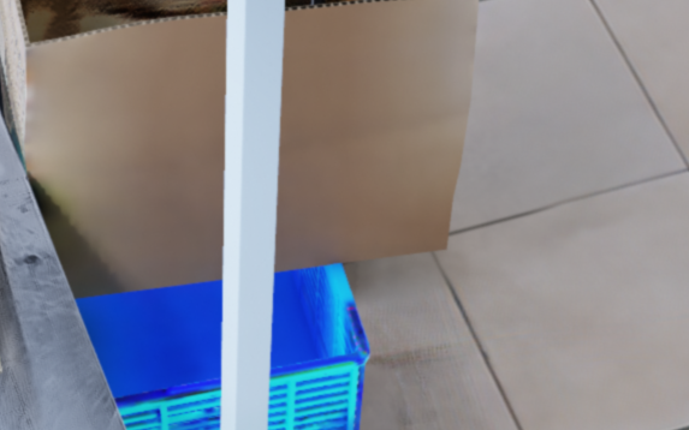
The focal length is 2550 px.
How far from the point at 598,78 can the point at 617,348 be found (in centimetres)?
48.8

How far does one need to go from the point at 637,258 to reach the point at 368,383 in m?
0.43

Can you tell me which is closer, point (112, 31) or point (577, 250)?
point (112, 31)

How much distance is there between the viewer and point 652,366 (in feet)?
11.11

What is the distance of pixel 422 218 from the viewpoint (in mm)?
2697

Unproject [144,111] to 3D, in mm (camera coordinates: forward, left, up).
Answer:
(2478, 194, 101)

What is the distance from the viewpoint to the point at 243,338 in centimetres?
186.0

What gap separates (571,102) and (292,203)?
1.12 meters

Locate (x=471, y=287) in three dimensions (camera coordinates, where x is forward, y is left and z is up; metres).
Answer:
(3.458, -0.173, -0.099)

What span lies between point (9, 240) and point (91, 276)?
0.24 m

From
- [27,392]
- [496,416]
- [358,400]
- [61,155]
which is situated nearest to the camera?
[27,392]

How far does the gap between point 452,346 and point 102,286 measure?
0.83m

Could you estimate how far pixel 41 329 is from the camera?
7.767 ft

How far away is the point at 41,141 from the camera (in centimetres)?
248.0

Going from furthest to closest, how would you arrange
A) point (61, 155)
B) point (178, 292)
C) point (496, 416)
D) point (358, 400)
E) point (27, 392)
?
point (496, 416)
point (178, 292)
point (358, 400)
point (61, 155)
point (27, 392)

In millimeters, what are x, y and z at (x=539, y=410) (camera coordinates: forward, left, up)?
(3335, -255, -256)

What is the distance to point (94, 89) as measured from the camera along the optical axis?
8.021 feet

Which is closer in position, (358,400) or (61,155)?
(61,155)

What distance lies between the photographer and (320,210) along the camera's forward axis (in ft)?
8.70

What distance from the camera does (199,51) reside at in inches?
96.07

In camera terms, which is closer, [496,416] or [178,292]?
[178,292]

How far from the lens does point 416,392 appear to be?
3345mm

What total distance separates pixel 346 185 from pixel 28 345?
0.43 metres
